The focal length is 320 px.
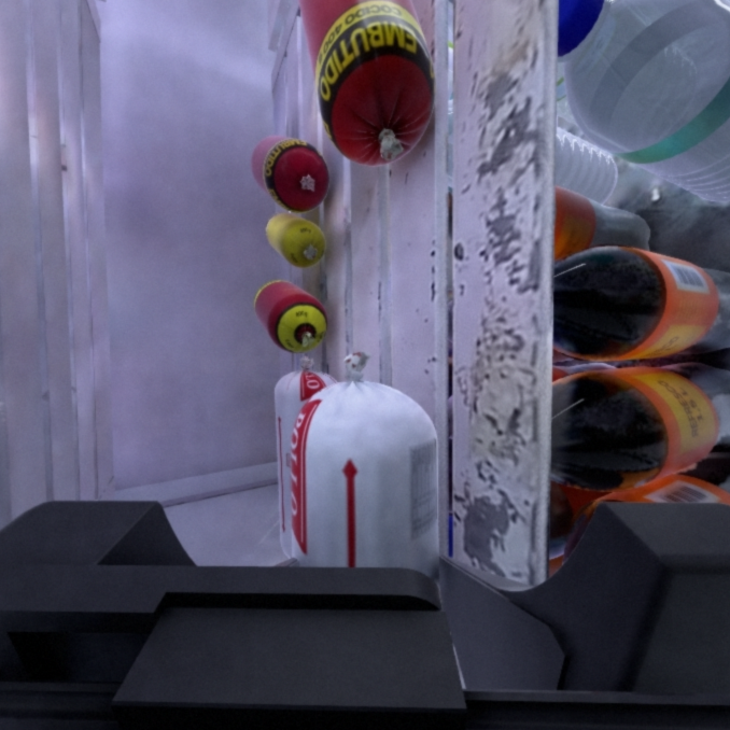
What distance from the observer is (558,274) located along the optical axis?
20.8 centimetres

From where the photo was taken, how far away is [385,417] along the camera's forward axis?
0.117 meters

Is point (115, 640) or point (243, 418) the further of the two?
point (243, 418)

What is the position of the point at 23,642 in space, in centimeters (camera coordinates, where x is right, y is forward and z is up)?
(-3.7, 3.4, -3.0)

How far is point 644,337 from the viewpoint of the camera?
0.725 ft

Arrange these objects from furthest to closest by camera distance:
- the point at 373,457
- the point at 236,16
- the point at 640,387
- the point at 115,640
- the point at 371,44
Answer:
the point at 236,16 → the point at 640,387 → the point at 371,44 → the point at 373,457 → the point at 115,640

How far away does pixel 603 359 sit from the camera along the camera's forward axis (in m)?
0.245

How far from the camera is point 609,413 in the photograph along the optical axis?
0.212 m

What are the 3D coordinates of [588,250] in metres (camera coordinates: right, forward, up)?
(0.158, 0.228, 0.083)

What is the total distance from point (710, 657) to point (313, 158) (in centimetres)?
34.1

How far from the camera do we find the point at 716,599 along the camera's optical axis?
39mm

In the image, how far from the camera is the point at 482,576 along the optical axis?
97mm

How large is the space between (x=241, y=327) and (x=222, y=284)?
0.077m

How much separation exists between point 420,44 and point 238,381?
0.502 metres

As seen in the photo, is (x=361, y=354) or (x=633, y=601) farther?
(x=361, y=354)

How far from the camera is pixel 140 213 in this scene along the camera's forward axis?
0.463m
